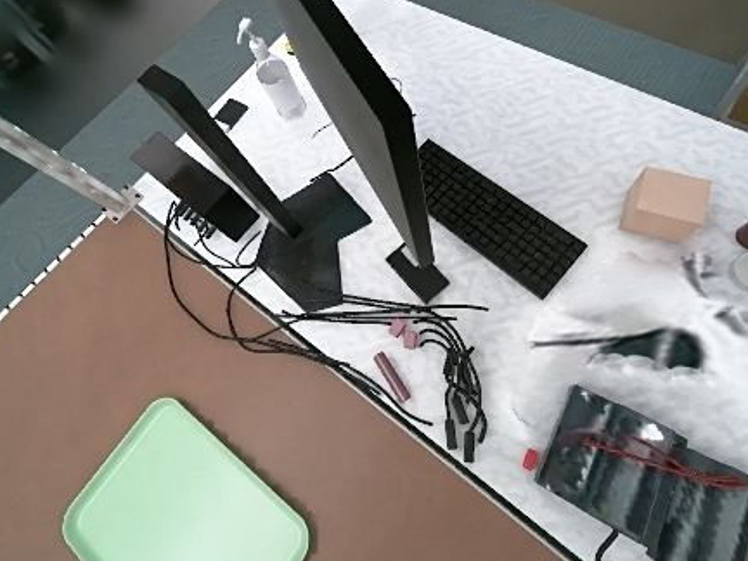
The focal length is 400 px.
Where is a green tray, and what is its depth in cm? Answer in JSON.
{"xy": [224, 541], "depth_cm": 63.7}
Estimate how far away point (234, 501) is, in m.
0.656
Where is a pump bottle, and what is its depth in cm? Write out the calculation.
Position in the image: (279, 80)
Opposite edges: (241, 20), (299, 117)
Span in the image = √((299 - 241)² + (117 - 20)²) = 113 px
True span ≈ 22.8 cm
Depth = focal length × true span / span in the image = 400 × 22.8 / 113 = 80.7 cm
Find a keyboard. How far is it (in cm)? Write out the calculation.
Position in the image: (492, 229)
Opposite edges: (470, 247), (507, 191)
Span in the image = √((507 - 470)² + (247 - 191)²) = 67 px
True span ≈ 13.4 cm
Depth = focal length × true span / span in the image = 400 × 13.4 / 67 = 80.0 cm
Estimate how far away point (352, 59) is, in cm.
34.9
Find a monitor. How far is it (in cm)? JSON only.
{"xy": [362, 90], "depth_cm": 33.5}
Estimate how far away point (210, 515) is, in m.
0.653
